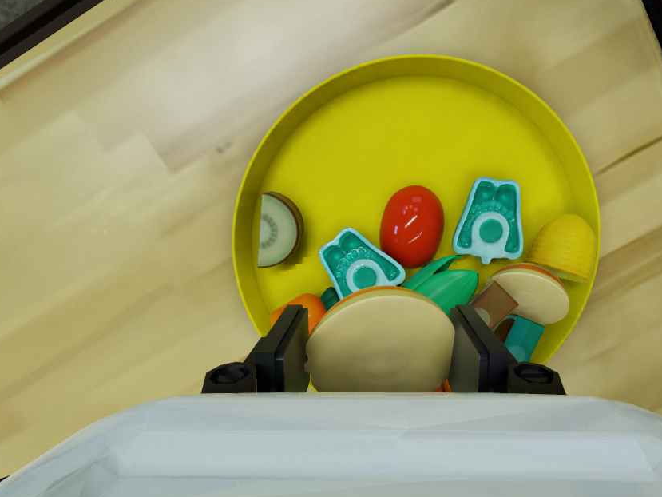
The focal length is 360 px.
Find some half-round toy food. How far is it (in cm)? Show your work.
Pixel: (277, 212)
Edges: (279, 263), (284, 195)
Size in pixels = √((284 - 279)² + (263 - 195)²) = 68 px
True size ≈ 4.7 cm
Depth = focal length · true size / size in pixels = 360 · 4.7 / 68 = 24.9 cm
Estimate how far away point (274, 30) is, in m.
0.24
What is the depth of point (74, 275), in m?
0.26
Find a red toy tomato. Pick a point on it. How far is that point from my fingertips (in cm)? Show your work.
Where the fingertips would meet: pixel (378, 339), depth ≈ 13.8 cm
Red toy tomato: pixel (419, 209), depth ≈ 23.7 cm
Forward = object depth - fingertip depth = 23.7 - 13.8 = 9.9 cm
Right of the fingertips ≈ 2.9 cm
Down from the fingertips ≈ -5.8 cm
Total distance = √(forward² + right² + down²) = √(9.9² + 2.9² + (-5.8)²) = 11.8 cm
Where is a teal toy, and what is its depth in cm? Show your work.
Pixel: (496, 208)
Edges: (487, 177), (487, 264)
Size in pixels = 264 - 177 = 87 px
True size ≈ 5.8 cm
Depth = focal length · true size / size in pixels = 360 · 5.8 / 87 = 24.0 cm
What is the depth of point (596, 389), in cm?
28.8
